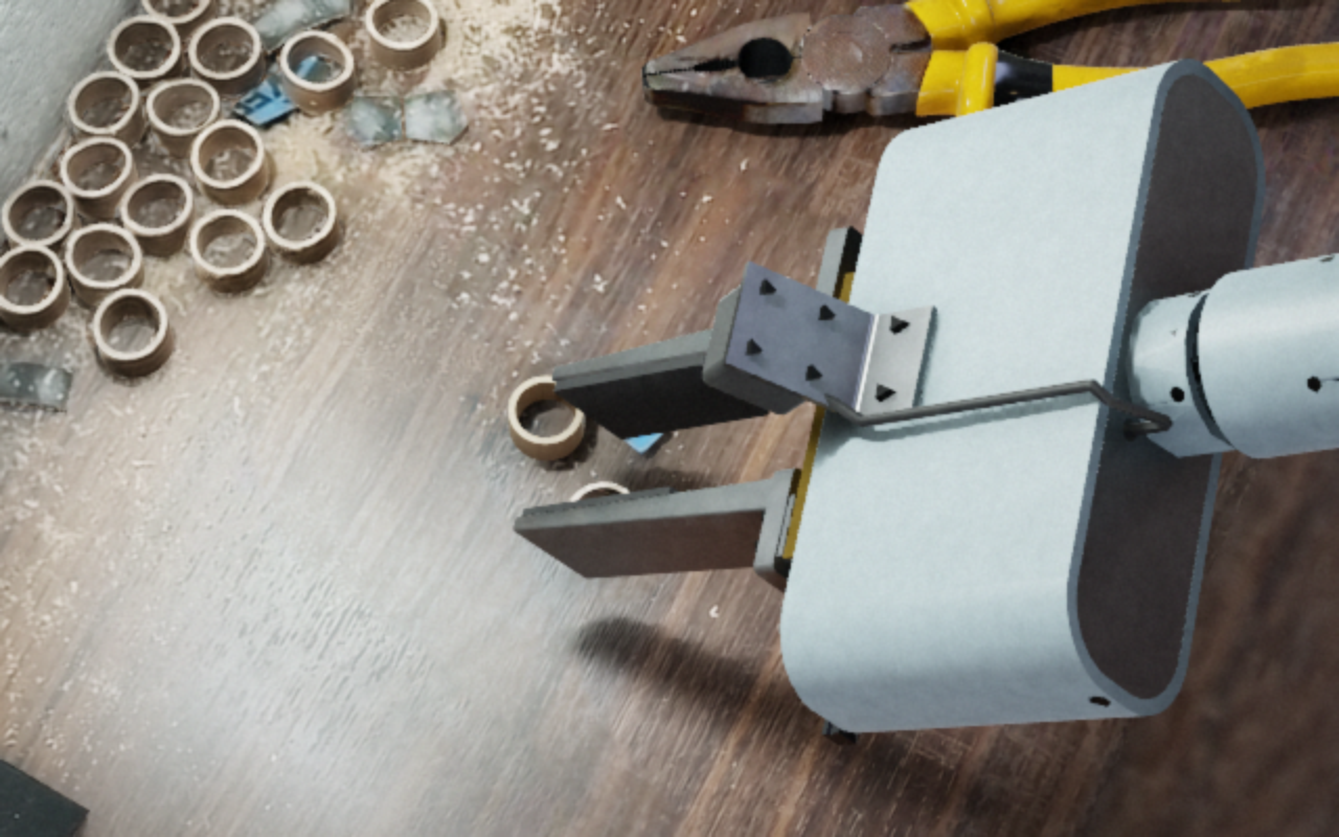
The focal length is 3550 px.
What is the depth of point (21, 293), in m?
0.982
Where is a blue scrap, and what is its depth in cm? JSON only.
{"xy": [264, 105], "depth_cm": 100.4}
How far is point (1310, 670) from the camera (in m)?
0.936
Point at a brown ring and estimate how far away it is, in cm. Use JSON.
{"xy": [229, 191], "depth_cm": 98.4}
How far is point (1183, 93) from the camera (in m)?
0.823
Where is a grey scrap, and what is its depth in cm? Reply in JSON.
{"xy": [38, 383], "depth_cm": 96.7}
